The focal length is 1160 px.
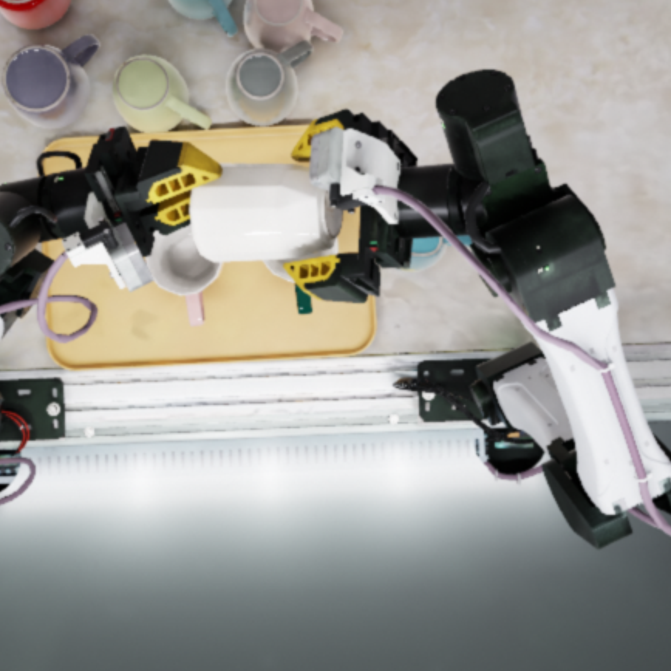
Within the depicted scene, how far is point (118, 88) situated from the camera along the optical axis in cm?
121.2

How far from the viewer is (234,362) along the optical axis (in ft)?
4.33

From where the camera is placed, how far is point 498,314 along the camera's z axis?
134.6 centimetres

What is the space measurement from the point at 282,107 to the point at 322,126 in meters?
0.34

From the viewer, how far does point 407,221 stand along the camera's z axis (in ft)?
2.90

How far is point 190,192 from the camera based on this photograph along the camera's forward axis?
37.57 inches

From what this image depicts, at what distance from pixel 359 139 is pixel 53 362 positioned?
617mm

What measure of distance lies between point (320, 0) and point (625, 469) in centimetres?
69.6

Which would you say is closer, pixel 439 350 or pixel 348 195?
pixel 348 195

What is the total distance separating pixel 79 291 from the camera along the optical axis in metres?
1.32

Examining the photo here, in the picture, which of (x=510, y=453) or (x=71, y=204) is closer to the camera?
(x=71, y=204)

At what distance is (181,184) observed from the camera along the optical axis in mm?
939

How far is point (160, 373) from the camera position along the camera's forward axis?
1334mm

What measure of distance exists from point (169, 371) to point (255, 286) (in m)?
0.14

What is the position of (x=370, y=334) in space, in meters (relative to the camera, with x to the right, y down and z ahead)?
(0.040, -0.001, 1.335)

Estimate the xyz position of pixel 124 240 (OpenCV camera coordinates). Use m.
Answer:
(-0.167, -0.075, 0.906)
